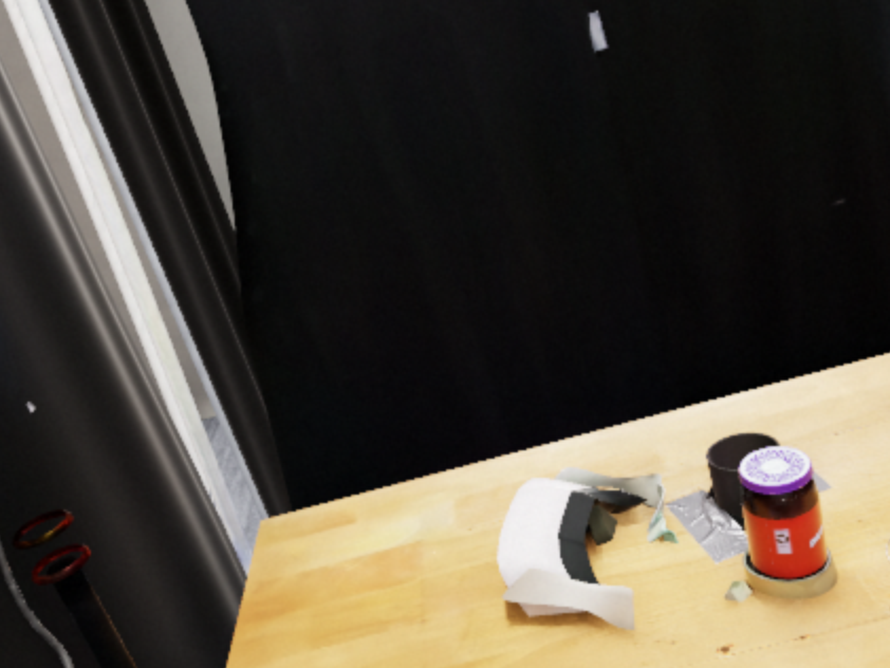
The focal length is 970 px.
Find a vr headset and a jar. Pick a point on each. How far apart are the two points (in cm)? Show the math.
Vr headset: pixel (561, 516), depth ~ 102.7 cm
Jar: pixel (776, 537), depth ~ 90.5 cm
Gap across the image ~ 18.6 cm
Depth gap = 102.7 - 90.5 = 12.2 cm
Distance = sqrt(gap across the image**2 + depth gap**2) = sqrt(18.6**2 + 12.2**2) = 22.2 cm
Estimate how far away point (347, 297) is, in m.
1.481
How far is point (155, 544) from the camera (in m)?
1.116
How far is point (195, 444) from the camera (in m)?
1.643
